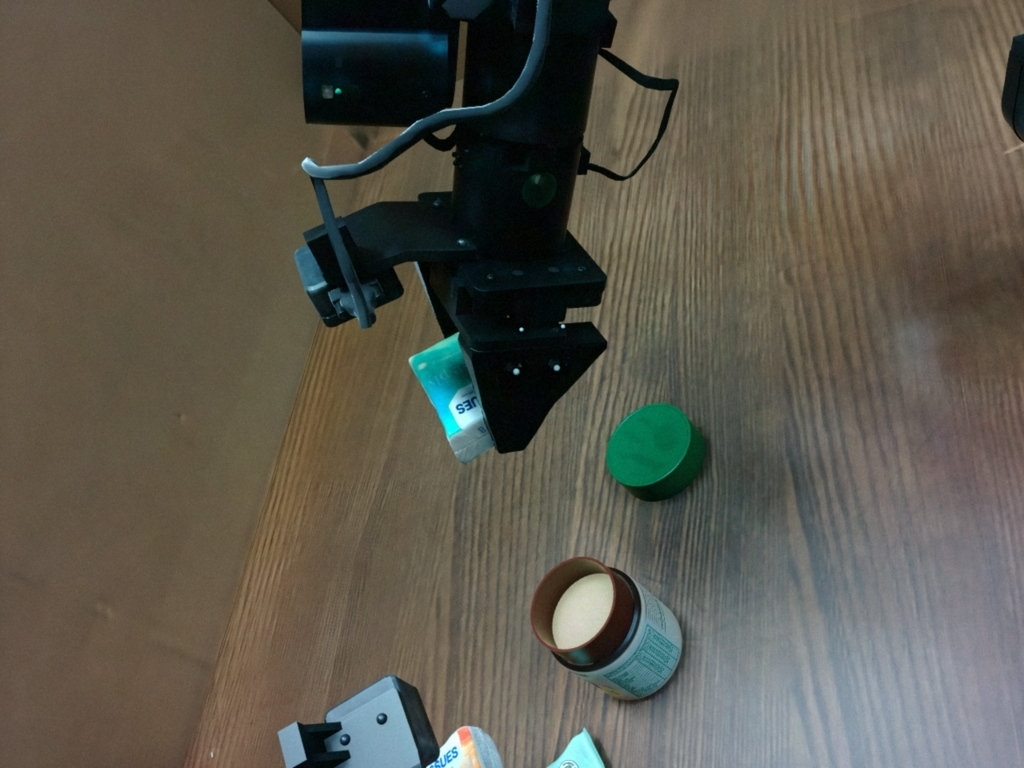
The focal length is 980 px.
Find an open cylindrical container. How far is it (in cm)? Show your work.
Location: (584, 637)
Edges: (540, 583), (673, 672)
Size in pixels = sqrt((673 - 540)^2 + (672 - 583)^2) = 160 px
Actual size ≈ 9.8 cm
Depth = focal length * actual size / size in pixels = 980 * 9.8 / 160 = 60.0 cm
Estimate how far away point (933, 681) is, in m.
0.517
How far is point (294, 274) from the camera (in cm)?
107.2
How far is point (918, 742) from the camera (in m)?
0.505
